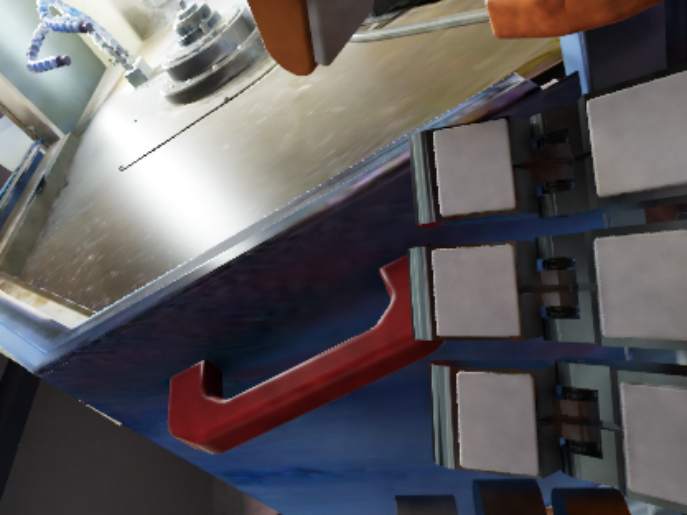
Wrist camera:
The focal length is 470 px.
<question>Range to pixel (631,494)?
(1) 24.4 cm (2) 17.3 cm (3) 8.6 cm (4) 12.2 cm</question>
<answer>4</answer>
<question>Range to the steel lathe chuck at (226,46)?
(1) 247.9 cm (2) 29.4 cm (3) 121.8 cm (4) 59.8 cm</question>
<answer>4</answer>
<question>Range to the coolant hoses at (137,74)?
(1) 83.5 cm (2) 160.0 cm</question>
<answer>1</answer>
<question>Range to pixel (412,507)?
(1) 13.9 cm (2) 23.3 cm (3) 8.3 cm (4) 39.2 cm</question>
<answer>2</answer>
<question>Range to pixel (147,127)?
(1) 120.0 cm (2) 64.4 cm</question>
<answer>2</answer>
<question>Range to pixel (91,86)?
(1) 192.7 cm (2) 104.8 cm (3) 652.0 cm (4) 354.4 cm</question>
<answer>2</answer>
